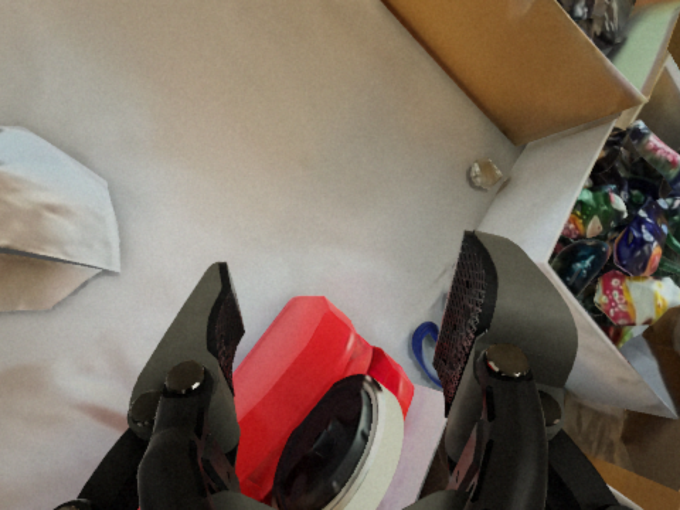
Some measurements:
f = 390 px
How far is the green figurine located at (676, 247) from where the picture was taken?
A: 39 cm
B: 59 cm
Answer: A: 39 cm
Work out how far the red white yellow ornament located at (614, 293) is from the blue painted figurine located at (650, 220).
A: 27 cm
B: 8 cm
C: 15 cm
Answer: B: 8 cm
Tell me: the point at (339, 463) or the red white yellow ornament located at (614, 293), which is nearer the camera?
A: the red white yellow ornament located at (614, 293)
B: the point at (339, 463)
Answer: B: the point at (339, 463)
What is the depth value of the point at (629, 65)?
A: 18 cm
B: 35 cm
Answer: B: 35 cm
